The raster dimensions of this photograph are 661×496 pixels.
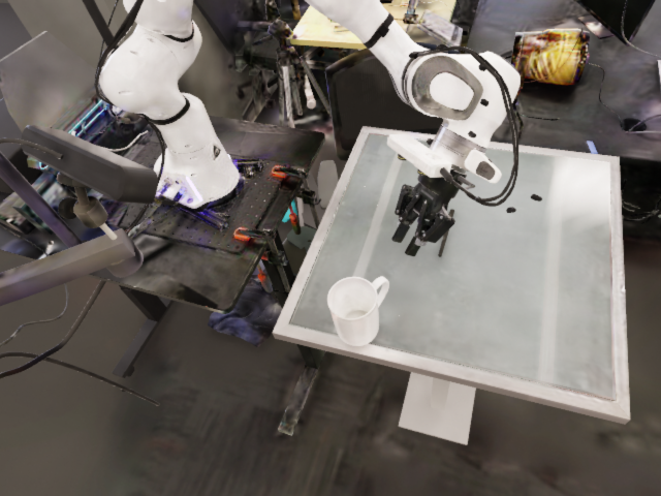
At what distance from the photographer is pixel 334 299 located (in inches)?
34.37

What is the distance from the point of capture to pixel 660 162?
1.765 metres

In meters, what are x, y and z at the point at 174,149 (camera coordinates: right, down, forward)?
(-0.344, -0.218, 1.064)

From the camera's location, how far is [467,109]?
0.721m

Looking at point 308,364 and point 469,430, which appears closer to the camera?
point 469,430

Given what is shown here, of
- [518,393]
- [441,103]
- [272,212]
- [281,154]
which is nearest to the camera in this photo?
[441,103]

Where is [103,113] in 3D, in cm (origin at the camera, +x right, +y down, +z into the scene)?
(-61.1, -36.5, 131.3)

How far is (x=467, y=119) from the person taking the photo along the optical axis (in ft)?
2.438

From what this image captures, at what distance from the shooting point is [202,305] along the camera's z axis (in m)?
1.042

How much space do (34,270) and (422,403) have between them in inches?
65.35

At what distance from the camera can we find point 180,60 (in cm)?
93.4

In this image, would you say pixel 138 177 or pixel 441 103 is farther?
pixel 441 103

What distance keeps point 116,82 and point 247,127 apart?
0.565 m

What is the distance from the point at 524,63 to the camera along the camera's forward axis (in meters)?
1.767

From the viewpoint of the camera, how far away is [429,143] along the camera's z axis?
809 millimetres

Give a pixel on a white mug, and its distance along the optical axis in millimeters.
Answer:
(354, 323), 824 millimeters

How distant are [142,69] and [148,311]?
1493 millimetres

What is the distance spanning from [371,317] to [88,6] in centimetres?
129.2
